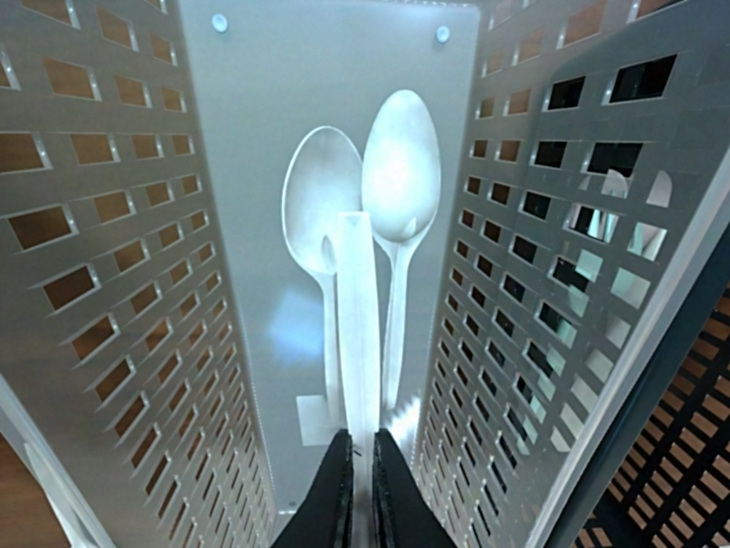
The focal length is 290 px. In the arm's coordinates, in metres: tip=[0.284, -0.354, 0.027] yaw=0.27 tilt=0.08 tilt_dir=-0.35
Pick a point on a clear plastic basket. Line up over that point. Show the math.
Clear plastic basket: pixel (302, 80)
Going straight down, the gripper lands at: (357, 333)
Gap right in the picture ≈ -0.020 m
Gap up in the picture ≈ 0.116 m
Picture right, in the arm's axes = (cos(yaw), sin(yaw)) = (cos(0.27), sin(0.27)) = (0.964, 0.267)
Picture up, in the arm's axes = (-sin(yaw), cos(yaw)) = (-0.267, 0.964)
Move = gap right * picture right + gap up * picture up = -0.020 * (0.964, 0.267) + 0.116 * (-0.267, 0.964) = (-0.050, 0.106) m
New position = tip + move = (0.284, -0.354) + (-0.050, 0.106) = (0.234, -0.248) m
Length of the move = sqrt((-0.050)^2 + 0.106^2) = 0.117 m
Lined up before the move (within 0.02 m)? 0.117 >= 0.02, so no
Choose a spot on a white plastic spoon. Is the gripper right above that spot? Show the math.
White plastic spoon: pixel (400, 207)
Going straight down, the gripper lands at: (357, 333)
Gap right in the picture ≈ 0.017 m
Gap up in the picture ≈ 0.072 m
Picture right, in the arm's axes = (cos(yaw), sin(yaw)) = (cos(0.27), sin(0.27)) = (0.964, 0.267)
Picture up, in the arm's axes = (-sin(yaw), cos(yaw)) = (-0.267, 0.964)
Move = gap right * picture right + gap up * picture up = 0.017 * (0.964, 0.267) + 0.072 * (-0.267, 0.964) = (-0.003, 0.074) m
New position = tip + move = (0.284, -0.354) + (-0.003, 0.074) = (0.281, -0.280) m
Length of the move = sqrt((-0.003)^2 + 0.074^2) = 0.074 m
Lined up (within 0.02 m)? 0.074 >= 0.02, so no
